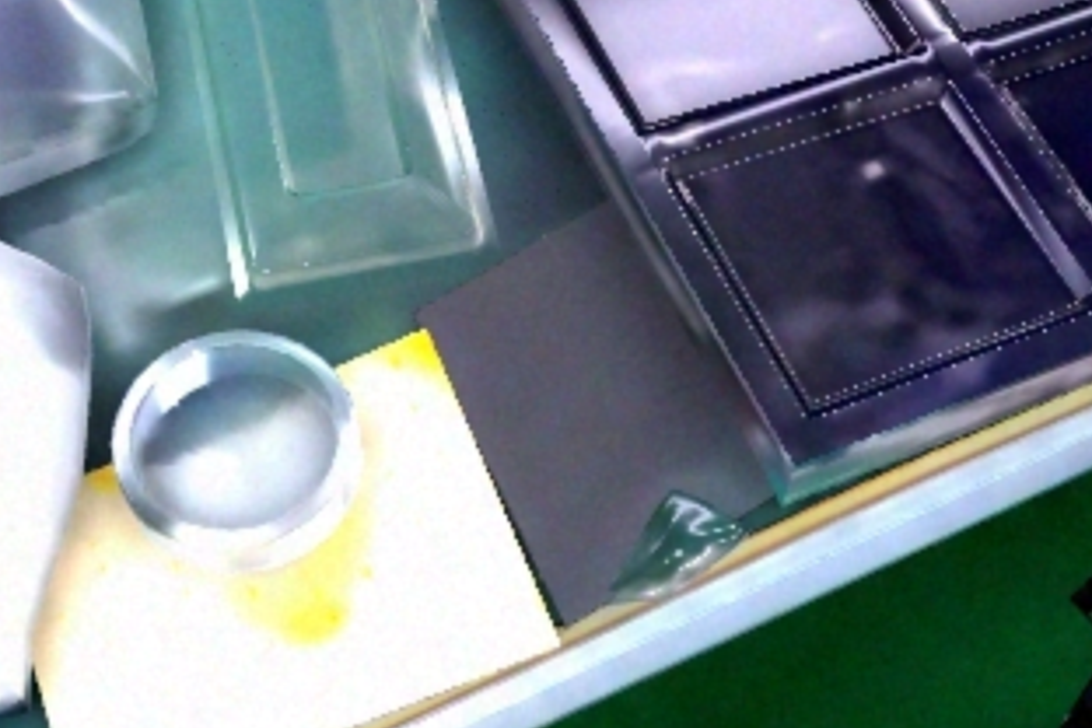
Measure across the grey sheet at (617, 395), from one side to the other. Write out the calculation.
Actual size ≈ 6.9 cm
Edges: (489, 468), (696, 351)
Apparent size = √((696 - 489)² + (468 - 351)²) = 238 px
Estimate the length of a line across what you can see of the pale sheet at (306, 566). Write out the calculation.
Actual size ≈ 13.1 cm
Edges: (38, 681), (492, 488)
Apparent size = √((492 - 38)² + (681 - 488)²) = 493 px
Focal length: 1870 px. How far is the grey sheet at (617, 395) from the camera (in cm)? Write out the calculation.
Distance from the camera = focal length · actual size / apparent size = 1870 · 6.9 / 238 = 54.2 cm
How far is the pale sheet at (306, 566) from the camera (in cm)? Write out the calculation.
Distance from the camera = focal length · actual size / apparent size = 1870 · 13.1 / 493 = 49.7 cm
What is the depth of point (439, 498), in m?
0.514
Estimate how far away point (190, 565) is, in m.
0.505
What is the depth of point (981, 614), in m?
1.000
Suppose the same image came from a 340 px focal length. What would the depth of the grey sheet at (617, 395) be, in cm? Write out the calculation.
Distance from the camera = focal length · actual size / apparent size = 340 · 6.9 / 238 = 9.9 cm
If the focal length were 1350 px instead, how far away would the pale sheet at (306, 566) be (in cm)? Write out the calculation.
Distance from the camera = focal length · actual size / apparent size = 1350 · 13.1 / 493 = 35.9 cm
